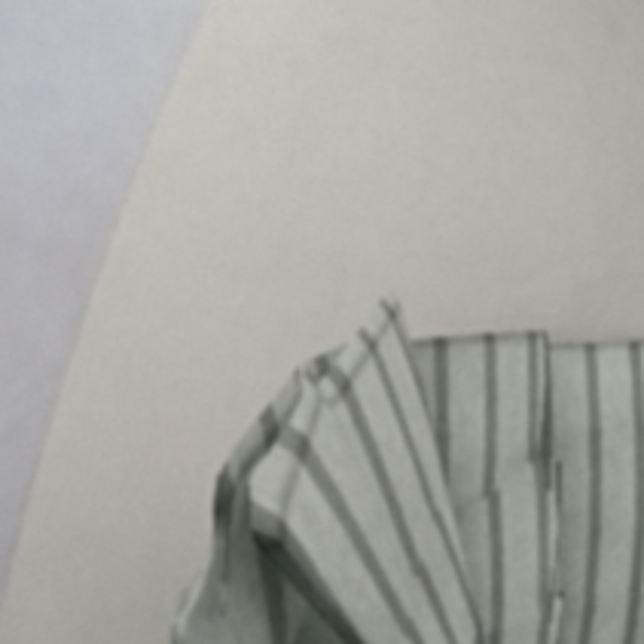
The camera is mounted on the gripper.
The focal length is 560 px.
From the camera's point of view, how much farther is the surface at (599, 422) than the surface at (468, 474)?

roughly 4.6 cm

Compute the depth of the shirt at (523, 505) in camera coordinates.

roughly 23.7 cm

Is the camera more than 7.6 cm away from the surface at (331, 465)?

yep

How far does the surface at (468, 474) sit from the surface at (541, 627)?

roughly 9.4 cm

